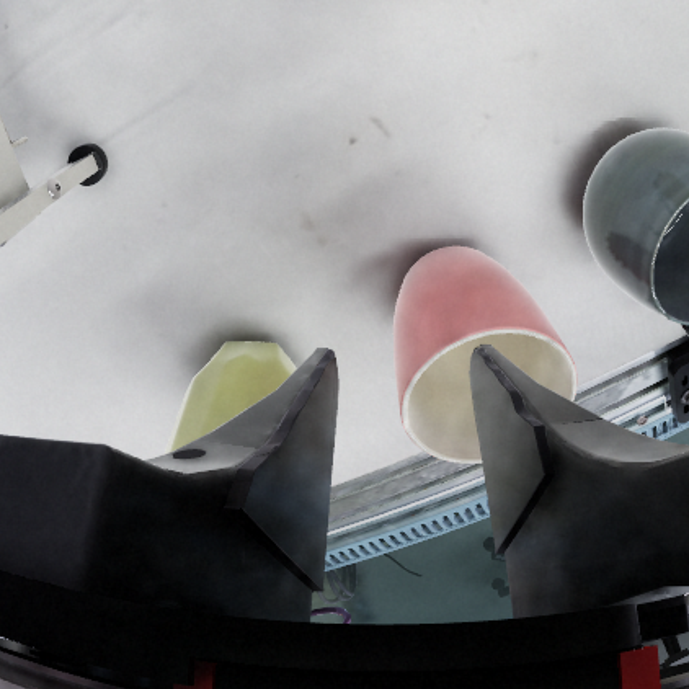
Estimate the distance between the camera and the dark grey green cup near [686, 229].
266 mm.
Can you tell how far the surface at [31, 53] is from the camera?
216 mm.
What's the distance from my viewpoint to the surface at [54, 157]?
253 mm.
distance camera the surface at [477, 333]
201 mm.
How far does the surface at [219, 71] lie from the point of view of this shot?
232 mm.
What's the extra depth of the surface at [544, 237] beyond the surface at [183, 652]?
261 mm.
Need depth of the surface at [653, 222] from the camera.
195 mm.
